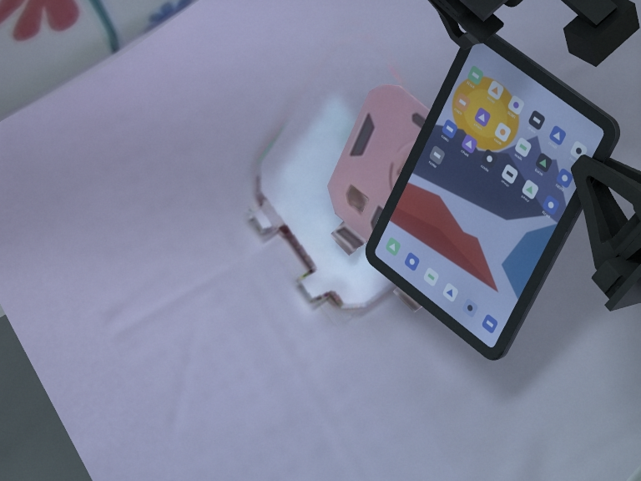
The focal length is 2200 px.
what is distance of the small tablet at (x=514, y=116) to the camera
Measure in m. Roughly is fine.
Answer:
1.5 m
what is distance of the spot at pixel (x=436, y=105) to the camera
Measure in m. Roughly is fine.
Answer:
1.6 m
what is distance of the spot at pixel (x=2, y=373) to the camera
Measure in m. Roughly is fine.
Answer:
2.6 m
